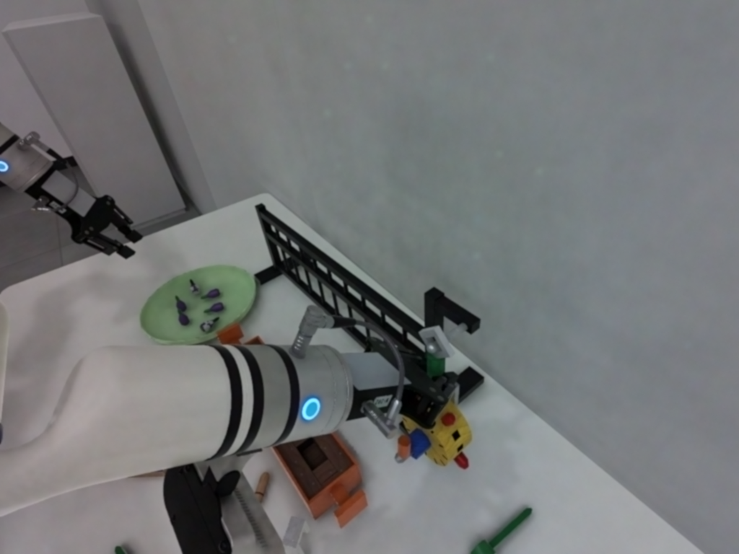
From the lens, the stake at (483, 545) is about 37.5 cm away.
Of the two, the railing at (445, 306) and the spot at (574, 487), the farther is the spot at (574, 487).
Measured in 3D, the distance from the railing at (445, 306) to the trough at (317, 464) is 24.0 cm.
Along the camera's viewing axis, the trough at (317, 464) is 45.0 cm out.
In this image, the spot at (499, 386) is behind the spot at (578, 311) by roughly 15.5 cm.
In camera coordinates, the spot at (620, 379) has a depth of 36.8 cm.
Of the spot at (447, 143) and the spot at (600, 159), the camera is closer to the spot at (600, 159).
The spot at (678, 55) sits 23.3 cm from the camera.
